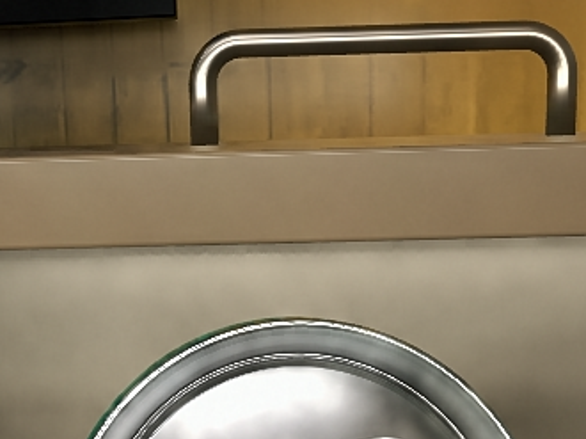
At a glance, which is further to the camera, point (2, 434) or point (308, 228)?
point (2, 434)

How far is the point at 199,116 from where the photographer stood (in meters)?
0.243

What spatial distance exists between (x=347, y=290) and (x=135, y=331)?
0.075 meters

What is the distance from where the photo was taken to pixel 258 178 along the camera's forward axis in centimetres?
17.3

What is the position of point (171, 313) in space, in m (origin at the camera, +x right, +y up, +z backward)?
(-0.042, -0.033, -0.297)

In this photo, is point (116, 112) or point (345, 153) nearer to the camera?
point (345, 153)

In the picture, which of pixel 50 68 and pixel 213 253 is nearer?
pixel 213 253

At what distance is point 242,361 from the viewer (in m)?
0.101

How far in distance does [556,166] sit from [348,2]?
0.833m

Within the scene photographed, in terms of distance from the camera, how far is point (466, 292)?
0.302 meters

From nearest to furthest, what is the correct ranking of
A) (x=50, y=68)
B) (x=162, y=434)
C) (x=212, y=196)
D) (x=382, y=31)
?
1. (x=162, y=434)
2. (x=212, y=196)
3. (x=382, y=31)
4. (x=50, y=68)

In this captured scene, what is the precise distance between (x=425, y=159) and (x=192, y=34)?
0.831m

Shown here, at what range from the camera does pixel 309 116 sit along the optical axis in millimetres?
987

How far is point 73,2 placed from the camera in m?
0.879

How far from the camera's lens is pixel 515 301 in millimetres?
303

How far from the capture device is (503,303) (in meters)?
0.303

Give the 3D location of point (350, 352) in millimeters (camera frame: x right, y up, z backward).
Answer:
(7, -16, -100)

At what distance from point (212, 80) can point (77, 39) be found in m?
0.771

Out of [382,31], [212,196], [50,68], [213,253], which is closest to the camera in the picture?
[212,196]

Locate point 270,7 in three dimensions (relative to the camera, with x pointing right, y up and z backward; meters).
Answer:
(-0.025, 0.236, -0.972)

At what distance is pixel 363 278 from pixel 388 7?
0.730 meters

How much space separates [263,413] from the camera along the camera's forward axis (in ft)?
0.315
